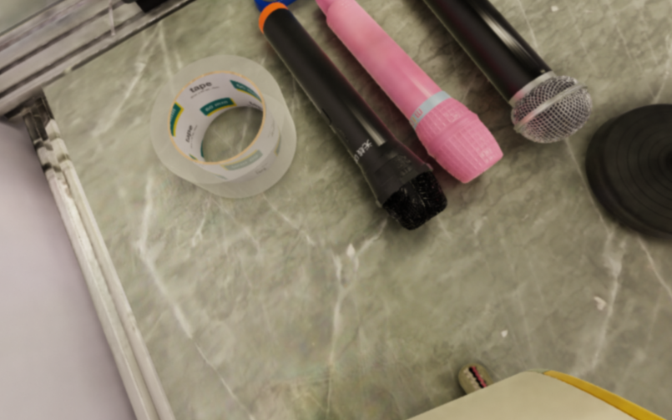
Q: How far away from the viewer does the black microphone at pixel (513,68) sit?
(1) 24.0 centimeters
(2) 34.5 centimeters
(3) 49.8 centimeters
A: (1) 24.0 centimeters
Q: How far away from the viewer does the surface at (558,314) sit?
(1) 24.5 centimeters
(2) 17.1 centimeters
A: (1) 24.5 centimeters
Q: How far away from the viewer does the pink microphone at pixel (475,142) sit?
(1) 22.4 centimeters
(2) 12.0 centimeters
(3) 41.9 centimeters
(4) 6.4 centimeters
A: (1) 22.4 centimeters
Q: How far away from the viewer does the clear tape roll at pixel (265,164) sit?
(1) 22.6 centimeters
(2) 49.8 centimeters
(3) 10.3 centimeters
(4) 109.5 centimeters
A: (1) 22.6 centimeters
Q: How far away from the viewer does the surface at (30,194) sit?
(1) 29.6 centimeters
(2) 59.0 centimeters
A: (1) 29.6 centimeters
